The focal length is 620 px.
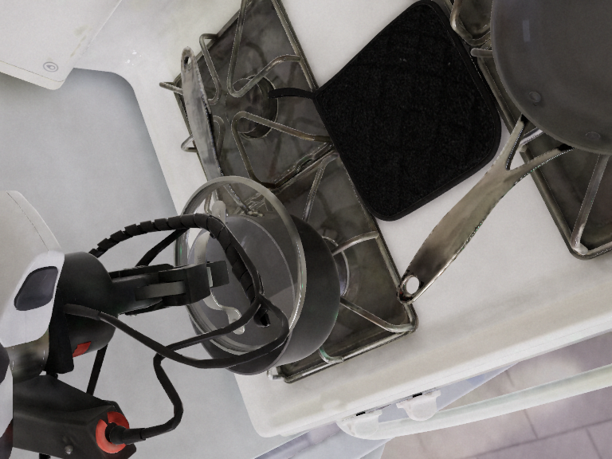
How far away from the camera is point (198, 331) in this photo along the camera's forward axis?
681mm

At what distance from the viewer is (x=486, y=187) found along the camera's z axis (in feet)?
1.542

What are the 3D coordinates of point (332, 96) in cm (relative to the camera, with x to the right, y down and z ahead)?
(2.9, -14.5, 67.4)

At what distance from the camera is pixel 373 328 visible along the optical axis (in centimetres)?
69.2

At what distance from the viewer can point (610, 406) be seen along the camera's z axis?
54.32 inches

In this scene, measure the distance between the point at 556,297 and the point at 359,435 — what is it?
1.087ft

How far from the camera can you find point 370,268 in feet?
2.274

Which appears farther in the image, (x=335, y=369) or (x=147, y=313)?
(x=147, y=313)

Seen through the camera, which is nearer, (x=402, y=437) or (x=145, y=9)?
(x=145, y=9)

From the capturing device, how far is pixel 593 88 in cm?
47.3

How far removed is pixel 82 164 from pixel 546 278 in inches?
23.83

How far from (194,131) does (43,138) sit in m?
0.299

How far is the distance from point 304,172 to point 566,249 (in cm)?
30.2

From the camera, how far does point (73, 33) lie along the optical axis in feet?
2.426

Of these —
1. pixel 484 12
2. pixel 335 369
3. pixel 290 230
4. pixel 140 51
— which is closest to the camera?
pixel 290 230

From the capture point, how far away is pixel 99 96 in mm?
907

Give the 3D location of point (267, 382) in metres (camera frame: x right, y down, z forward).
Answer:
(-0.049, 0.196, 0.788)
